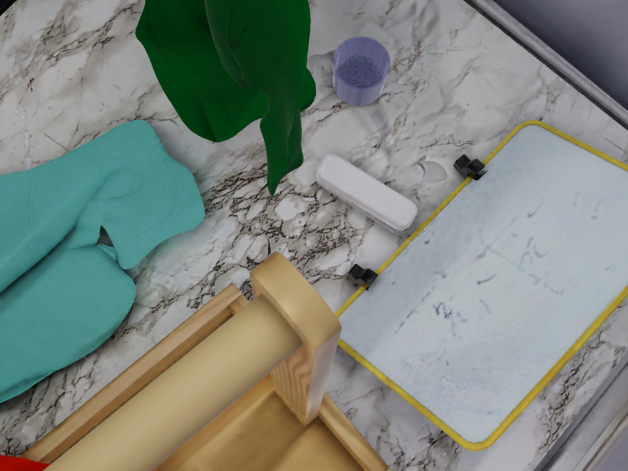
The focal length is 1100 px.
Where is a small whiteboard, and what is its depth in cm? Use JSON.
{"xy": [509, 253], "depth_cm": 100.7}
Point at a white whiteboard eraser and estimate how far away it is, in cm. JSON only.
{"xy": [329, 171], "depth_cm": 106.7}
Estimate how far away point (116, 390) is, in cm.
99.2
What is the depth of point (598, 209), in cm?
99.7
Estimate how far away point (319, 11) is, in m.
1.142
